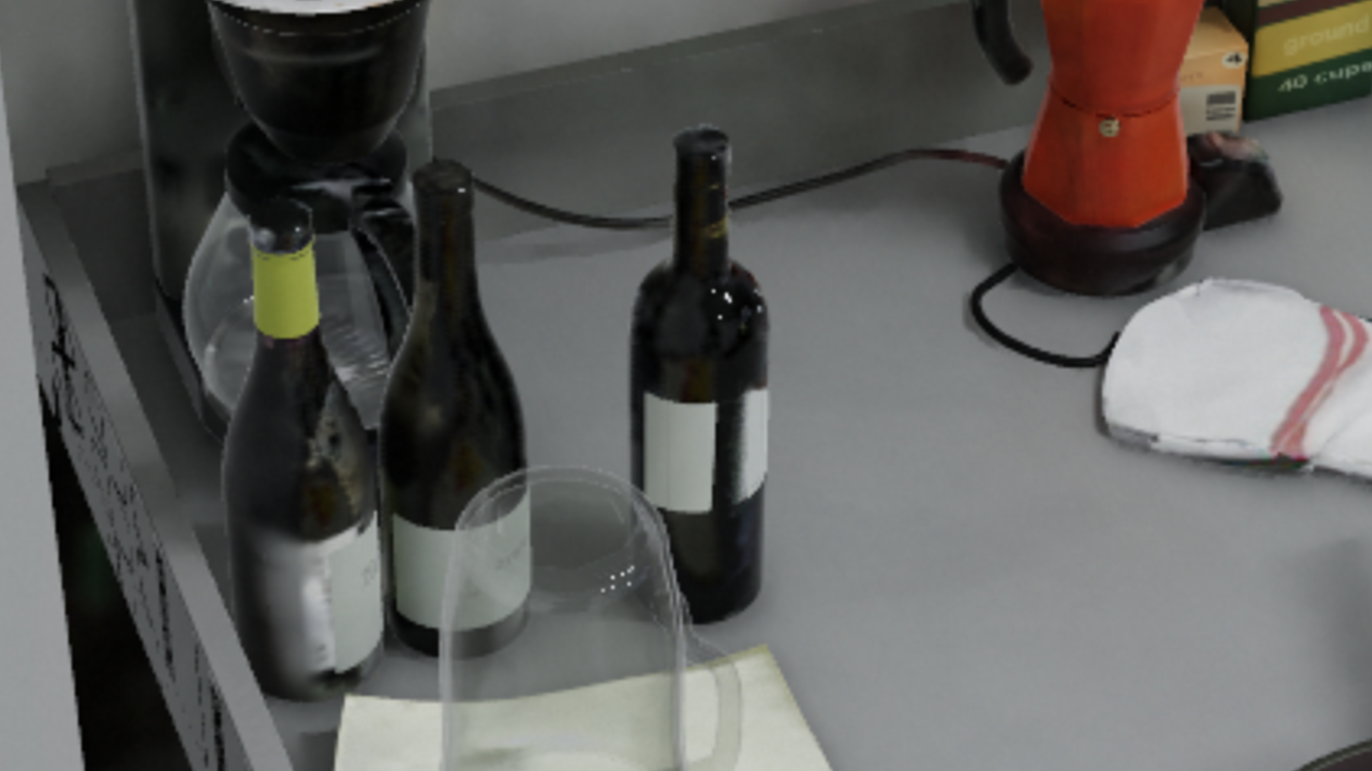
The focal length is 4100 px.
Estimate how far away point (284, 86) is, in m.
2.14
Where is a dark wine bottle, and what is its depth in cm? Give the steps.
Position in the image: (440, 460)
Opposite edges: (380, 408), (522, 408)
Size in the image = 522 - 380 = 142 px
Actual size: about 7.3 cm
Distance = focal length * actual size / size in the image = 4100 * 7.3 / 142 = 210.8 cm
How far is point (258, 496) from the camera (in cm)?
208.8
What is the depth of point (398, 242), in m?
2.17
